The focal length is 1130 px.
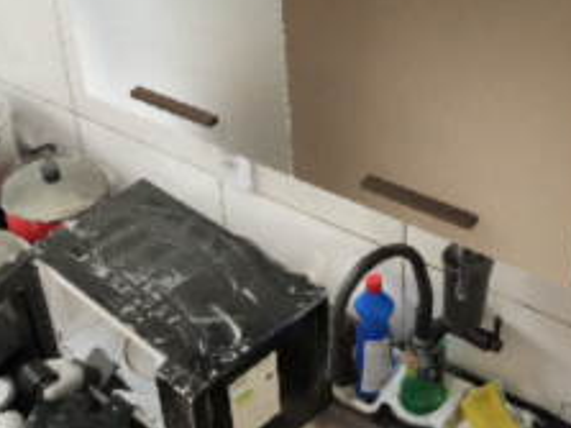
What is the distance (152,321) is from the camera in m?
1.818

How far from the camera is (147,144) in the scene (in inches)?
86.80

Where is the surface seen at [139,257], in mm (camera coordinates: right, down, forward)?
(-252, 75, 1943)

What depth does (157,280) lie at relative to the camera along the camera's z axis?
1894mm

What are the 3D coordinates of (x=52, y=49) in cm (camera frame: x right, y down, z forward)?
(-46.8, -32.9, 223.7)

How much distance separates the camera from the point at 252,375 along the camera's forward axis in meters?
1.787

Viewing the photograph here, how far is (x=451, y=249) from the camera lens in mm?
1755

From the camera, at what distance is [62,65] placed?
224.3 cm

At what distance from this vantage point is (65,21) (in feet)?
7.079

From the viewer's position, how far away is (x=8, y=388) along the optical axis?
1.736 metres

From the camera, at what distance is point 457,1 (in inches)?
47.65

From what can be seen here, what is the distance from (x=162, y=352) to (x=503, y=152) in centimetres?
70.3

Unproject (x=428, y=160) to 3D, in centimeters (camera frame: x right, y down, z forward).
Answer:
(16.6, -6.4, 136.1)
